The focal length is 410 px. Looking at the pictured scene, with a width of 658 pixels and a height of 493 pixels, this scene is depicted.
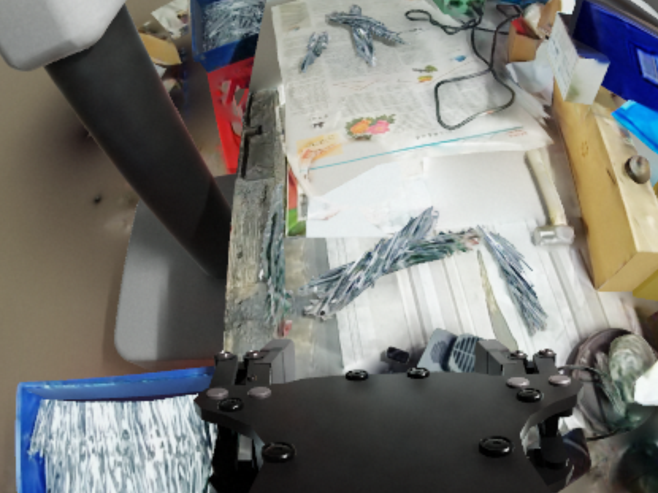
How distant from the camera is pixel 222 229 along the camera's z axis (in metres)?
0.767

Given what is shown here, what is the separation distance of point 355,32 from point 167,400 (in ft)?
2.196

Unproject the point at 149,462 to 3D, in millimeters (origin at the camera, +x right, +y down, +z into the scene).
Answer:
(-261, 302, 494)

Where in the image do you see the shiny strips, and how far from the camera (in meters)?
[99, 462], 0.497 meters

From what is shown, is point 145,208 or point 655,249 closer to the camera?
point 655,249

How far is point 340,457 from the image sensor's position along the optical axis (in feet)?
0.201

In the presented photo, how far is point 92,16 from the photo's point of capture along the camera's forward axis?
330mm

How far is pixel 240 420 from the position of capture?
7.7cm

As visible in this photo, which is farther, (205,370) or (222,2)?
(222,2)

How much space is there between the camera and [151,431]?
0.512 meters

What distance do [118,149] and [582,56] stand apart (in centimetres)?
59.4

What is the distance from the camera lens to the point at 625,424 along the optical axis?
0.302 metres

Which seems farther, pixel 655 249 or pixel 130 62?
pixel 130 62

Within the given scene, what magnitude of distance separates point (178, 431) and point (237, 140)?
97.5 centimetres

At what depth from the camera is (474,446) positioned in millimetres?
60

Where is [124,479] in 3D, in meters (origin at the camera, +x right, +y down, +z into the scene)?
(-0.309, 0.337, 0.489)

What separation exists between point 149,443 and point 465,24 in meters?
0.848

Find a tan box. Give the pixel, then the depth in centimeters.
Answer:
[633,217], 32.8 centimeters

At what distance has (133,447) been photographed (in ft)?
1.642
